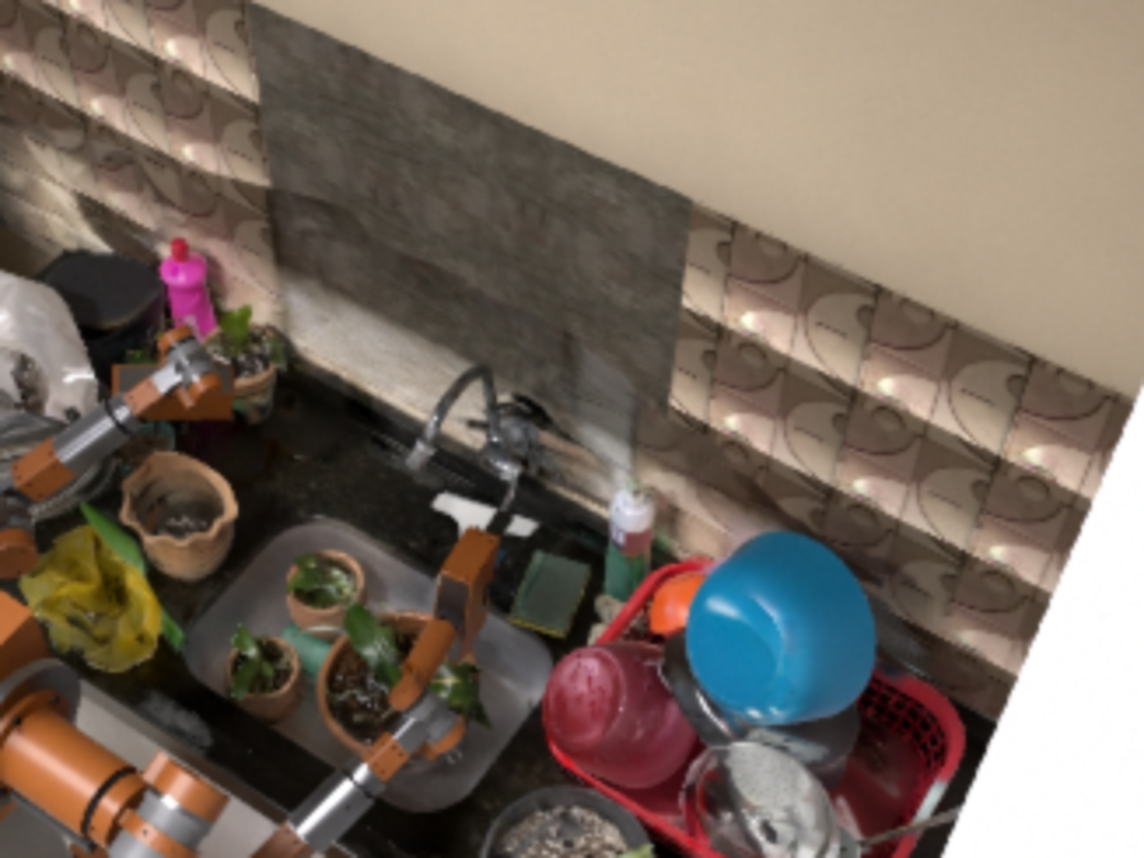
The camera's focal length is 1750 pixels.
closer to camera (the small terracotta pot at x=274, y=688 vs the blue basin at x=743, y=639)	The blue basin.
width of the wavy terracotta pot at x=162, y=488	0.14 meters.
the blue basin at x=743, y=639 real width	0.22 meters.
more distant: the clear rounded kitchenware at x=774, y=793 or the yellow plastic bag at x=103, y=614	The yellow plastic bag.
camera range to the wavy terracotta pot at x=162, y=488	2.45 meters.
